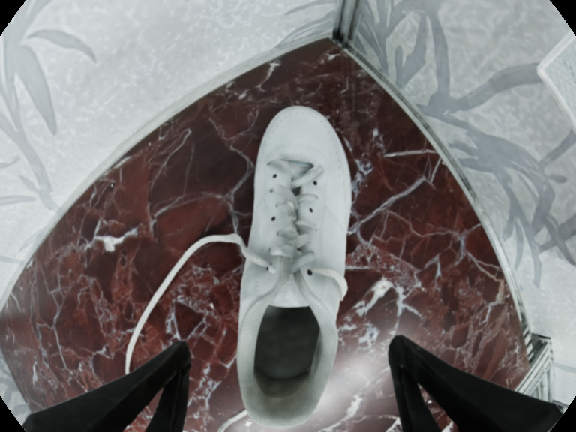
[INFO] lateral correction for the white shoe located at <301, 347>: Right by 13 millimetres
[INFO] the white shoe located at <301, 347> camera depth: 188 millimetres
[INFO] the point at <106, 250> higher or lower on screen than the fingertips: Higher
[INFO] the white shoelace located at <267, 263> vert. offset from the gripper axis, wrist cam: Up by 18 millimetres
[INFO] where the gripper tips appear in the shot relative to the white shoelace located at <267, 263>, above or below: Below
